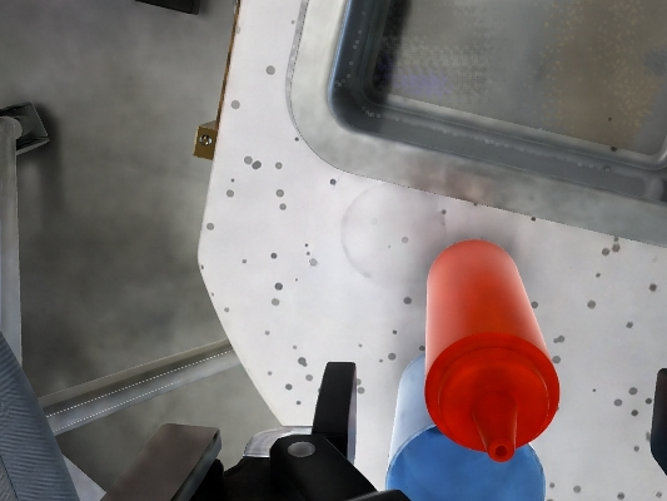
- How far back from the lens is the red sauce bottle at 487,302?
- 195 millimeters
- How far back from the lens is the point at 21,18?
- 800 millimeters
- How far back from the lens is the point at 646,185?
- 269 millimeters
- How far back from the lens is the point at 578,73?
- 303 millimeters
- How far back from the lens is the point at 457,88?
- 309 millimeters
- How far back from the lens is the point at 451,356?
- 177 millimeters
